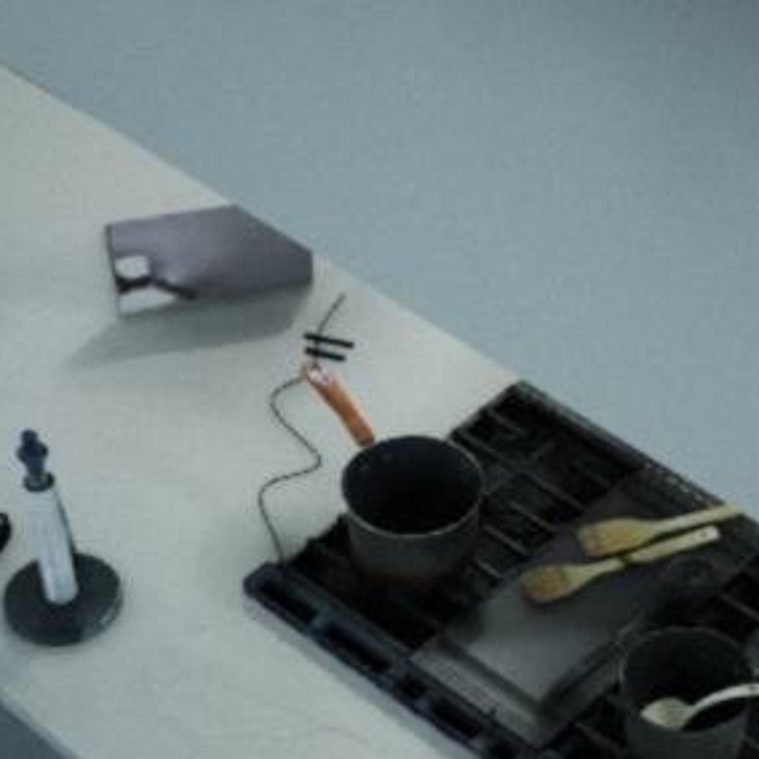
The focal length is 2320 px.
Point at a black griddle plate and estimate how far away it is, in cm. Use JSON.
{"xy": [530, 637], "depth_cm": 311.0}
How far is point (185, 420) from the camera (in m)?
3.427
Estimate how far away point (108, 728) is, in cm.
302.0
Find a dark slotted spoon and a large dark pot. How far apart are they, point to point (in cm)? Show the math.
Dark slotted spoon: pixel (589, 664), depth ~ 305.0 cm
Large dark pot: pixel (415, 543), depth ~ 307.1 cm
Offset in the image plane ~ 27.9 cm
Depth offset = 307.1 - 305.0 = 2.1 cm
Distance = sqrt(offset in the image plane**2 + depth offset**2) = sqrt(27.9**2 + 2.1**2) = 28.0 cm
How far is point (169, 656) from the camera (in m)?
3.108
